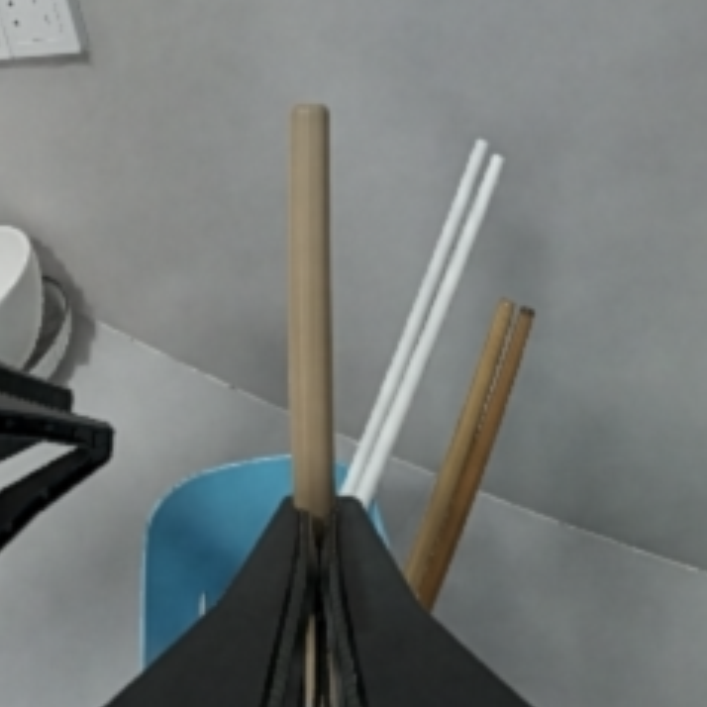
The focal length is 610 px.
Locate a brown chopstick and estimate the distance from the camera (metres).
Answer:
[435, 580], 0.154 metres

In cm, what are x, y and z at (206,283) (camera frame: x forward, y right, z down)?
(36.4, -8.9, -4.2)

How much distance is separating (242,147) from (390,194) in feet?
0.258

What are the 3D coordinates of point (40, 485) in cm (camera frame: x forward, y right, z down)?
(18.3, -10.3, 4.5)

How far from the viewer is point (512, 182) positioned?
0.205 meters

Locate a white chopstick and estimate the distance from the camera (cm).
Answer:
[375, 464], 19.1 cm

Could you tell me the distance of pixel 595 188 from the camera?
188 millimetres

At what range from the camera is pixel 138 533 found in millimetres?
356

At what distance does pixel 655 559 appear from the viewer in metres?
0.296

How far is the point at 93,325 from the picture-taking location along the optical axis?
51.1cm

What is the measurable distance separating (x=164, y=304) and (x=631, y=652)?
1.180ft

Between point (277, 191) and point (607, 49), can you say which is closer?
point (607, 49)

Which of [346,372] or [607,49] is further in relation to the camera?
[346,372]

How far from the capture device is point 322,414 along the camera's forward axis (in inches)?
3.13

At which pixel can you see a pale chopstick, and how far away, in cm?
[319, 473], 8.4 cm

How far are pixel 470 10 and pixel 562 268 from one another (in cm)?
9.9

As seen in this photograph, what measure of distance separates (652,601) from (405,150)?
0.256 metres

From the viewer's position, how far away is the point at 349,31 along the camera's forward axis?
198 millimetres

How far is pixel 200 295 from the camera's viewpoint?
377mm

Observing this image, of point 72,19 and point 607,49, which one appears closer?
point 607,49
